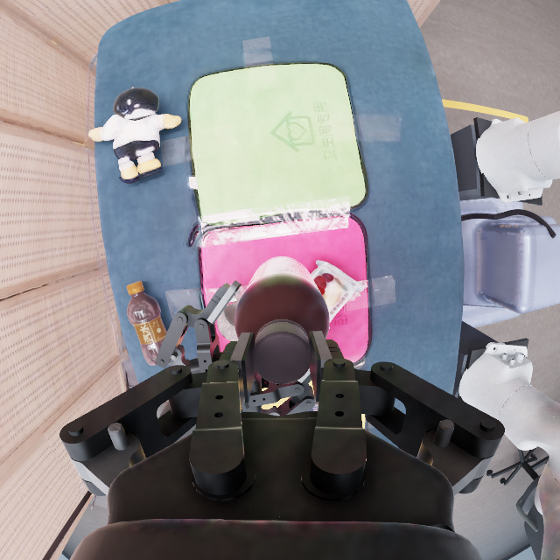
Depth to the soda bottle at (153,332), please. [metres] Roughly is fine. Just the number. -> 0.47
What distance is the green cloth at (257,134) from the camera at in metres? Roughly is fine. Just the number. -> 0.45
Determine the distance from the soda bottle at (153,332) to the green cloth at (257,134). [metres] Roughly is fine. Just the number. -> 0.39
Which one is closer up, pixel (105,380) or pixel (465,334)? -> pixel (465,334)
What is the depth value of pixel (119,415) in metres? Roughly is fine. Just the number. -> 0.07
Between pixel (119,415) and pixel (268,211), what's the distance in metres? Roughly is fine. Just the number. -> 0.43
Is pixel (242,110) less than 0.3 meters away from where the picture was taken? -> no
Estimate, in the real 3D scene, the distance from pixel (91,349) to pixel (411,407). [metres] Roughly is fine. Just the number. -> 1.27
